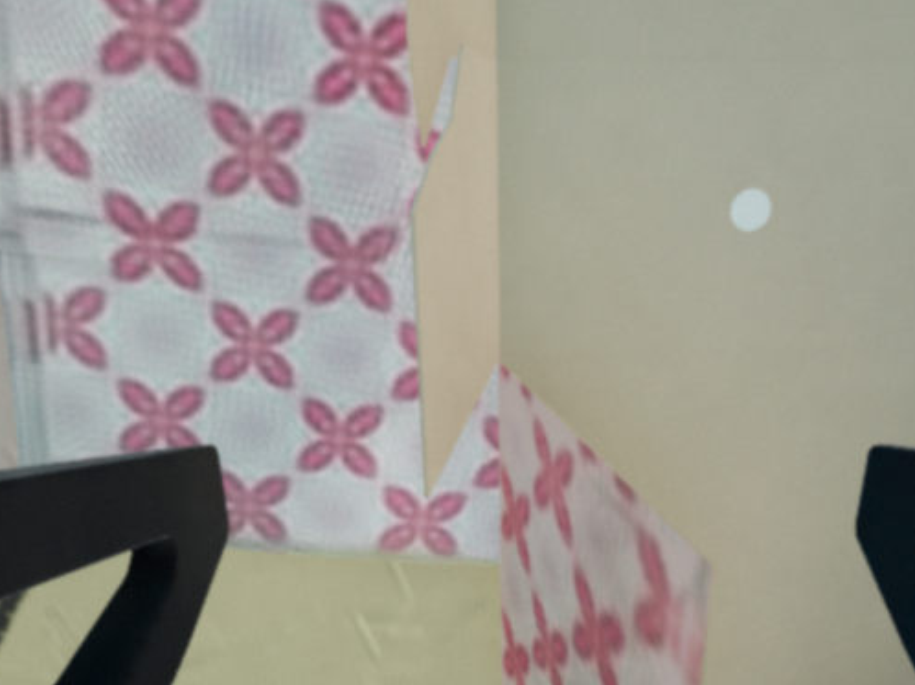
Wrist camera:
- In the end effector's frame, what displacement reaches the spot at <70, 92> in m? Answer in JSON. Positive means right and down and forward.
- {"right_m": -0.085, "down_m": -0.053, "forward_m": 0.050}
